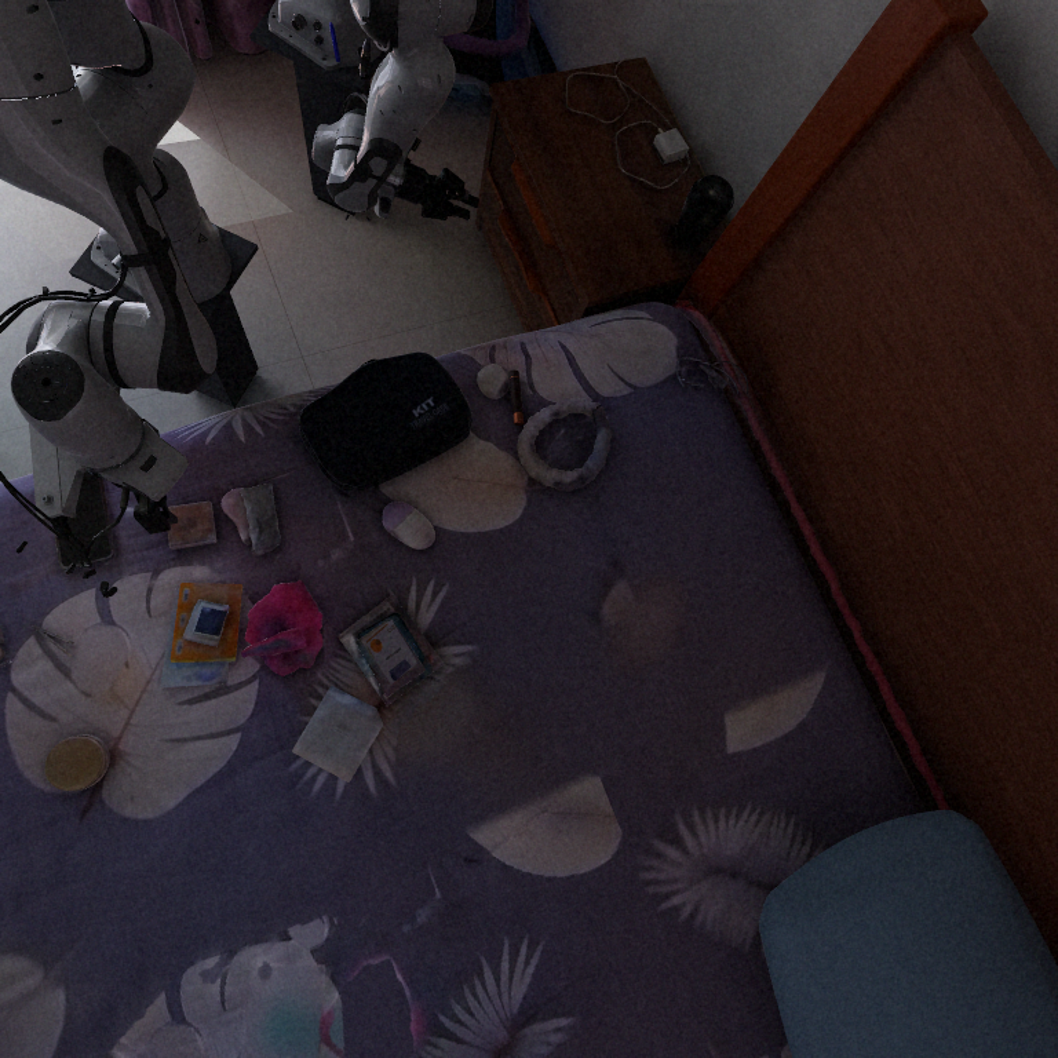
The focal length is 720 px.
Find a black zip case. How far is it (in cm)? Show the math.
Pixel: (358, 453)
Opposite edges: (314, 459), (453, 380)
Size in the image = sqrt((453 - 314)^2 + (459 - 380)^2) = 160 px
Physical size: about 26.5 cm
Distance = focal length * physical size / size in the image = 720 * 26.5 / 160 = 119.2 cm
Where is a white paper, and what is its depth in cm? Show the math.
Pixel: (345, 723)
Opposite edges: (312, 717), (368, 750)
Size in the image = sqrt((368 - 312)^2 + (750 - 717)^2) = 65 px
Physical size: about 10.0 cm
Distance = focal length * physical size / size in the image = 720 * 10.0 / 65 = 110.8 cm
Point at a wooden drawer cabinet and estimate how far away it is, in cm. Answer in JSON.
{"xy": [493, 197], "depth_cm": 171.2}
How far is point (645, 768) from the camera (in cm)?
118.0
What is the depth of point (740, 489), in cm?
132.8
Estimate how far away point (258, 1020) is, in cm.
99.4
